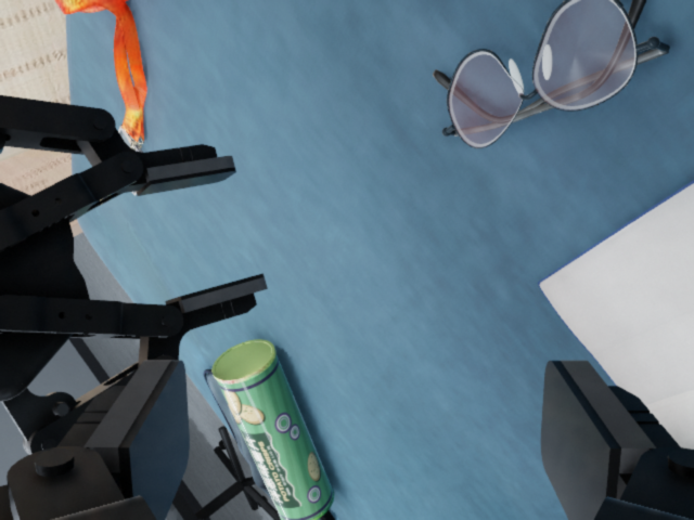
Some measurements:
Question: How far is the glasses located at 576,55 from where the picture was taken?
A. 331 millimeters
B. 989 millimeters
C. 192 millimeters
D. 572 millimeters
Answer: A.

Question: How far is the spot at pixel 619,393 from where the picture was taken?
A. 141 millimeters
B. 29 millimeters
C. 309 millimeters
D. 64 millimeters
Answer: A.

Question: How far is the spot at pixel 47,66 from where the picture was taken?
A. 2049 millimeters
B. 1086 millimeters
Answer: B.

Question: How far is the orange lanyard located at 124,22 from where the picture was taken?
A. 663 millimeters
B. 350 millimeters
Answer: A.

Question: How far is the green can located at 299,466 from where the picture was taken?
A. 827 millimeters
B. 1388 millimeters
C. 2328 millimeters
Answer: A.

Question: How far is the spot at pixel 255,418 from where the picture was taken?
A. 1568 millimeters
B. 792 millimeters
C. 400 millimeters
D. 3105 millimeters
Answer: B.

